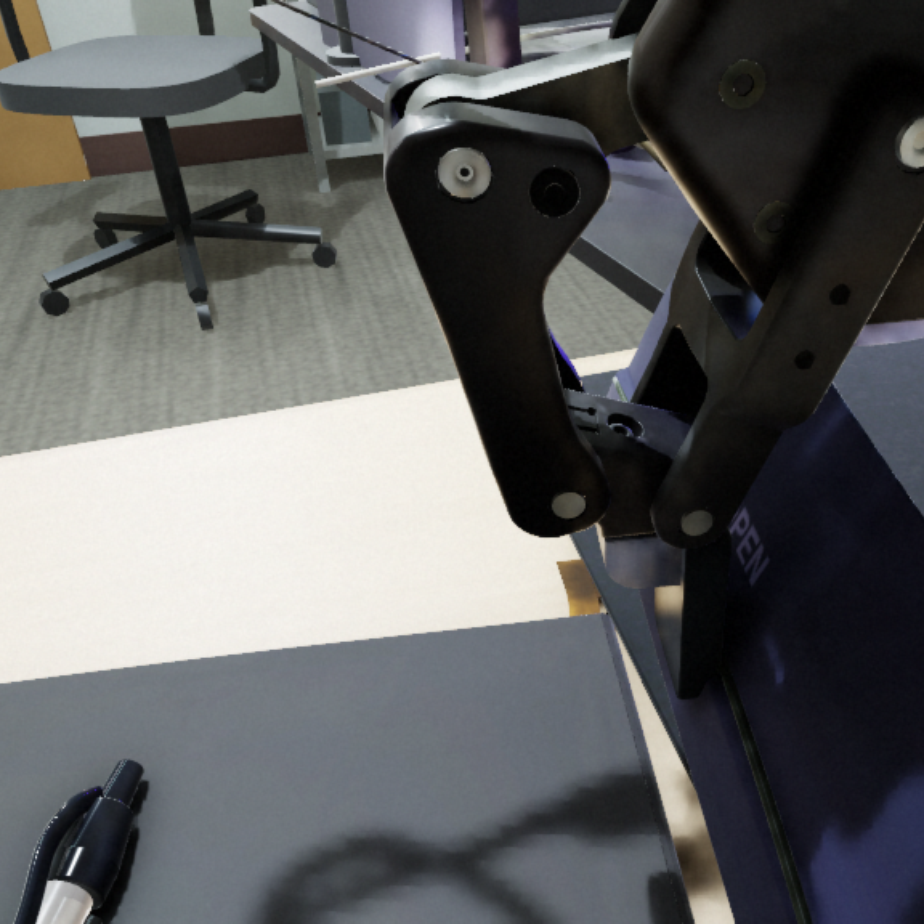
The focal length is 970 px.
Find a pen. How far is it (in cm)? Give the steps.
Position in the image: (77, 854)
Endpoints: (41, 832), (123, 856)
Span in the image = sqrt((123 - 41)**2 + (856 - 832)**2) = 85 px
Real span ~ 1.5 cm
Depth = focal length * real span / span in the image = 970 * 1.5 / 85 = 17.1 cm
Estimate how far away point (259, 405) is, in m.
1.799
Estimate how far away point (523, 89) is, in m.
0.109
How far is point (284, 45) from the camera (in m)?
1.025
